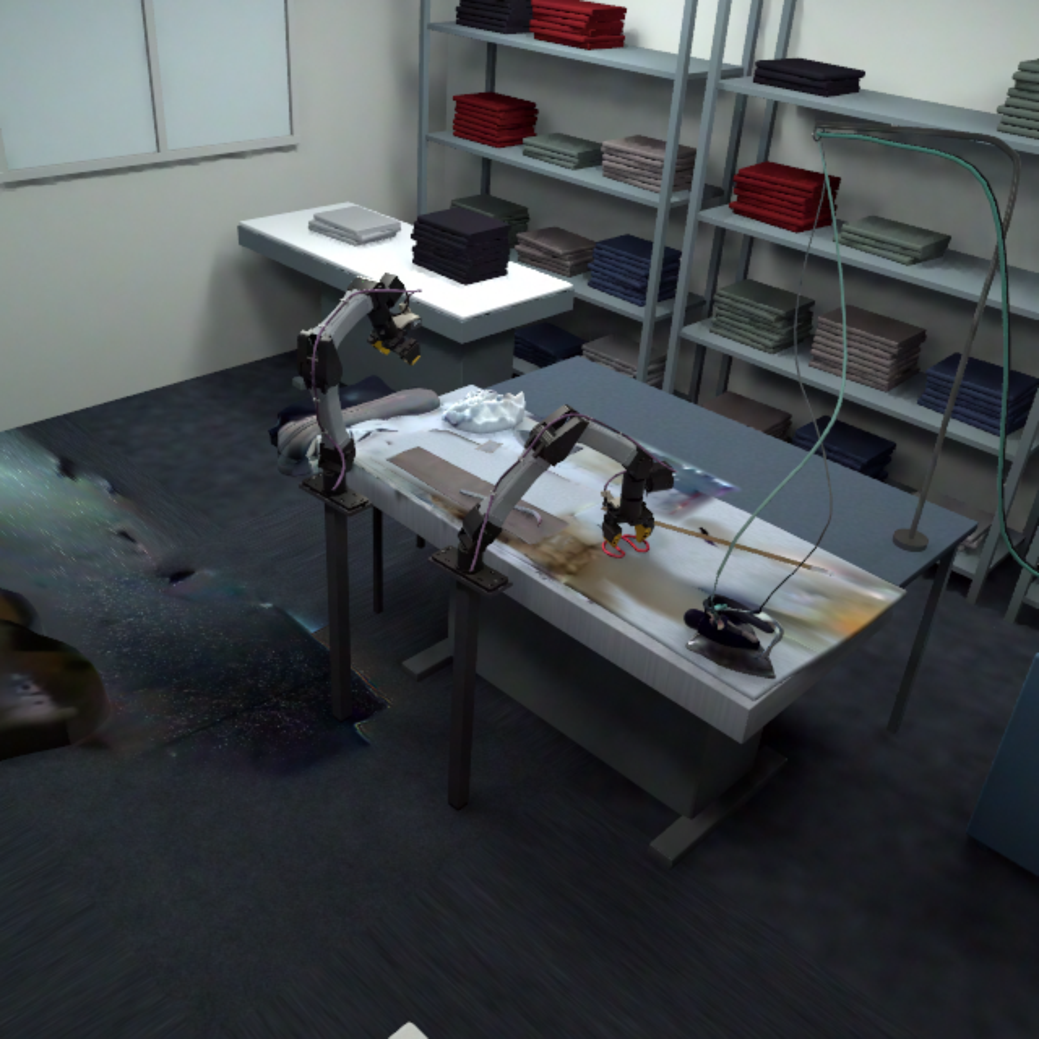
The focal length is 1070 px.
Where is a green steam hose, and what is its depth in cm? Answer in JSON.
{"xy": [718, 620], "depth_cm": 230.2}
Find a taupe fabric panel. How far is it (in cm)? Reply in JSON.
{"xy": [421, 463], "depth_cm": 306.0}
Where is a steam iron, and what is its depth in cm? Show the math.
Pixel: (723, 646)
Edge pixels: (683, 615), (770, 650)
Apparent span = sqrt((770 - 683)^2 + (650 - 615)^2) = 94 px
Actual span: about 21.8 cm
Distance from the camera = focal length * actual span / apparent span = 1070 * 21.8 / 94 = 248.1 cm
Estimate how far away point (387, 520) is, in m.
4.266
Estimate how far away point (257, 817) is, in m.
2.909
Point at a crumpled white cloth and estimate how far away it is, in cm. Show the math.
Pixel: (489, 406)
Edge pixels: (443, 411), (524, 411)
Apparent span = 524 - 443 = 81 px
Actual span: about 24.9 cm
Distance from the camera = focal length * actual span / apparent span = 1070 * 24.9 / 81 = 328.9 cm
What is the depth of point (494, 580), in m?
2.540
